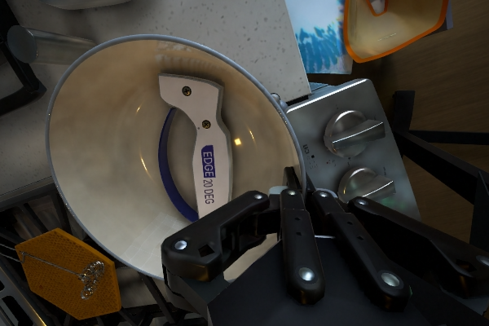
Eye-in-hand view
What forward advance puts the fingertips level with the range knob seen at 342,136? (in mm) 70mm from the fingertips.
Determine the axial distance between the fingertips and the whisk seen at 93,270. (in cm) Approx. 8.2cm.
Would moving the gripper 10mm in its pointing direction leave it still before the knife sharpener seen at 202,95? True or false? True
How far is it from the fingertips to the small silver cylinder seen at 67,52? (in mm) Estimated at 269mm.
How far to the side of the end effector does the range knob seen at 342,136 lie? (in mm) Estimate: 59mm right.
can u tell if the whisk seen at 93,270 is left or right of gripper Left, that's it.
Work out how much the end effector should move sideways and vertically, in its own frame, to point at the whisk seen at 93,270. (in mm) You'd move 259mm left and 190mm down.
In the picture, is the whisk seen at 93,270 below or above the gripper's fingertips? The whisk seen at 93,270 appears below the gripper's fingertips in the picture.
